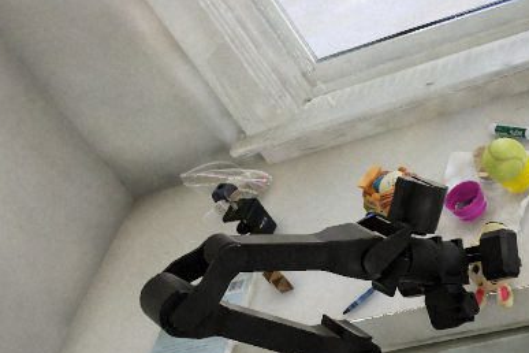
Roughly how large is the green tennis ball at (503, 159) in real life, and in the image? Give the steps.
Actual size ≈ 6.2 cm
Endpoints: (489, 175), (520, 143)
Size in the image = √((520 − 489)² + (175 − 143)²) = 45 px
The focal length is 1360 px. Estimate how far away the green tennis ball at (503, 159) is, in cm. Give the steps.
Distance from the camera = focal length × actual size / size in the image = 1360 × 6.2 / 45 = 187.4 cm
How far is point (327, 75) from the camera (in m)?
2.32
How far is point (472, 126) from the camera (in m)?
2.16
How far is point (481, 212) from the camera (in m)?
1.95
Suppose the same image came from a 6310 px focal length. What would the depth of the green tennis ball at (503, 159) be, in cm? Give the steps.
Distance from the camera = focal length × actual size / size in the image = 6310 × 6.2 / 45 = 869.4 cm
